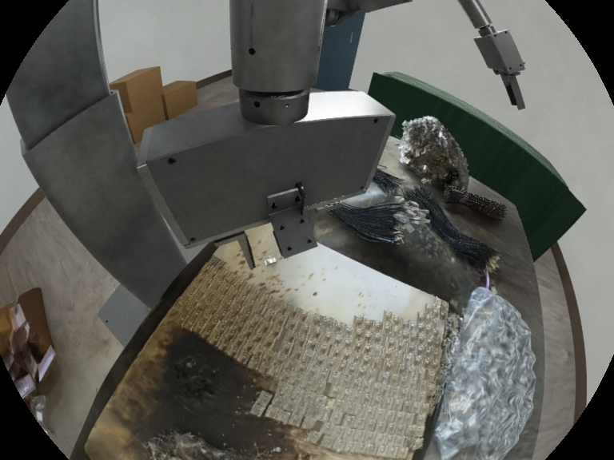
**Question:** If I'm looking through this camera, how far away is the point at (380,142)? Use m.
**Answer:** 0.156 m

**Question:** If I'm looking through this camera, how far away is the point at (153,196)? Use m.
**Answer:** 0.106 m

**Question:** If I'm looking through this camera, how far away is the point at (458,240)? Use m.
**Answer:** 0.393 m

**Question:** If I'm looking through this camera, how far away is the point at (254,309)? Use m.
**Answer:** 0.267 m

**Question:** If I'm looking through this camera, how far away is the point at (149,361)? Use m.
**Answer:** 0.202 m

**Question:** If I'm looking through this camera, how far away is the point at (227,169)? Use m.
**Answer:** 0.119 m

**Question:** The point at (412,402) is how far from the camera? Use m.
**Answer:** 0.205 m

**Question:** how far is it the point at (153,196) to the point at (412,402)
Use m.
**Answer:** 0.332 m

